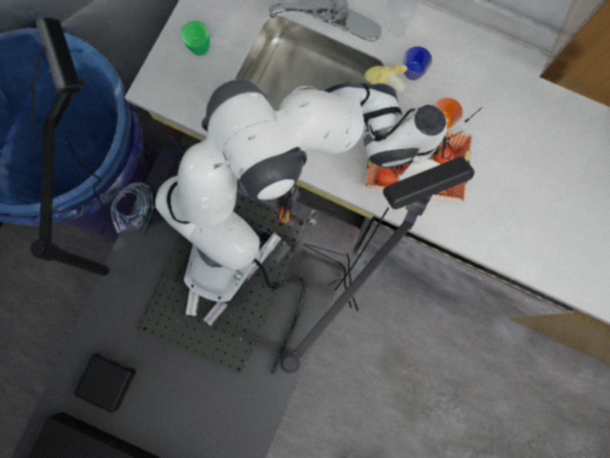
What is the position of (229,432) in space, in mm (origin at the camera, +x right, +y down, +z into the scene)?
(-203, 545, 1633)

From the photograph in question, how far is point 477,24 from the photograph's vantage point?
174.6cm

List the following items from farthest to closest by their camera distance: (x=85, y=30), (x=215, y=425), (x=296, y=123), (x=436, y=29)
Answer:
(x=85, y=30) > (x=436, y=29) > (x=215, y=425) > (x=296, y=123)

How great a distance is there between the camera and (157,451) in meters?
1.628

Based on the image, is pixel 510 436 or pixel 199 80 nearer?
pixel 199 80

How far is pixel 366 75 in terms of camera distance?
5.588 feet

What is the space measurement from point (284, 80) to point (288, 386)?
915 mm

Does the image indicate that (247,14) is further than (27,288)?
No

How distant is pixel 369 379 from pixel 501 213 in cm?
104.6

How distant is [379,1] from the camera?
176.2cm

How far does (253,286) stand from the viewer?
5.496 feet

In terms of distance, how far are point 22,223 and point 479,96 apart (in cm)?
135.3

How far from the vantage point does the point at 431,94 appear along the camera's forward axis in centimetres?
171.1

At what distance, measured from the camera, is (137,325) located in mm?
1682

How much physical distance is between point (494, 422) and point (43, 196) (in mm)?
1887

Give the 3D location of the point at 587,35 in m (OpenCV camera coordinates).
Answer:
(0.470, -0.321, 1.015)

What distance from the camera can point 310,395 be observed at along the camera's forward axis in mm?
2422

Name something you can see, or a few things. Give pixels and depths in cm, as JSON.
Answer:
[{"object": "green cup", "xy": [191, 37], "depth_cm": 172.5}, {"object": "tap lever", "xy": [338, 6], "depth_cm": 165.0}, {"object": "blue cup", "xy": [418, 57], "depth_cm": 169.8}]
